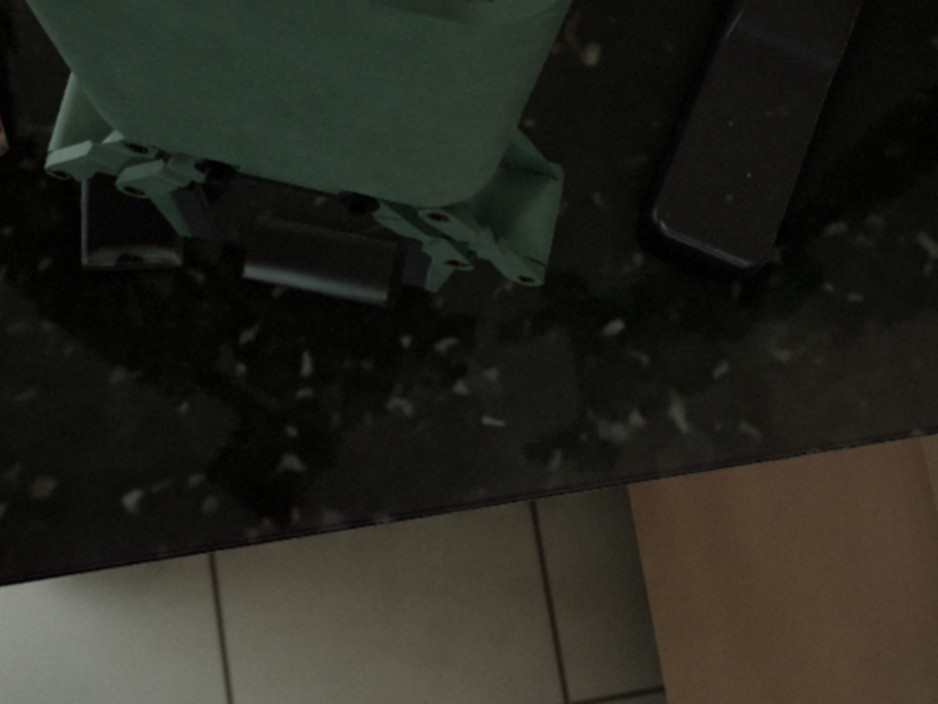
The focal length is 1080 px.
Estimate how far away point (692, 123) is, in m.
0.40
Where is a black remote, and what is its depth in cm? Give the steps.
Position in the image: (729, 168)
Edges: (687, 98), (808, 142)
Span in the image = sqrt((808 - 687)^2 + (142 - 98)^2) = 129 px
Real span: about 4.8 cm
Depth = focal length * real span / span in the image = 1080 * 4.8 / 129 = 40.2 cm
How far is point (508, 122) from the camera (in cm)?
20.5
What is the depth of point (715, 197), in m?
0.40
